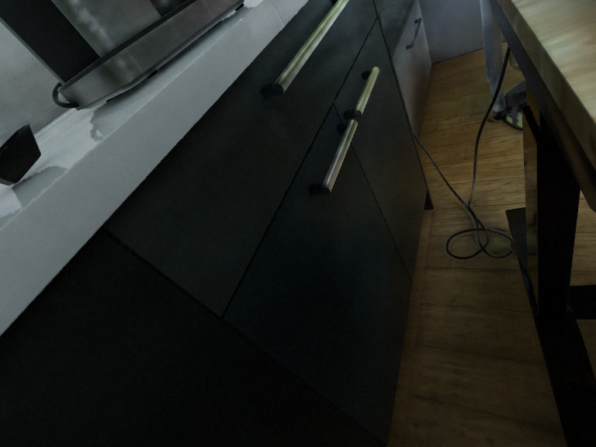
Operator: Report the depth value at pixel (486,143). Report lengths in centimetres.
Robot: 133.3 cm.
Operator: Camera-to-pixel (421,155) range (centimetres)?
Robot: 148.0 cm.
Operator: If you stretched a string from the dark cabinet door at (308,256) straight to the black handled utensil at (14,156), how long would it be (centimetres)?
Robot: 34.0 cm.
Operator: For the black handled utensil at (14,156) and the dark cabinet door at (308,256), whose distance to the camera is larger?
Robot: The dark cabinet door.
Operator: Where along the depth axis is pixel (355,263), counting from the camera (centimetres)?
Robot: 60.5 cm.
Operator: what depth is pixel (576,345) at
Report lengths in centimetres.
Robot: 64.9 cm.
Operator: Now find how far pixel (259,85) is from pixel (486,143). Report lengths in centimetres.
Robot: 128.7 cm.
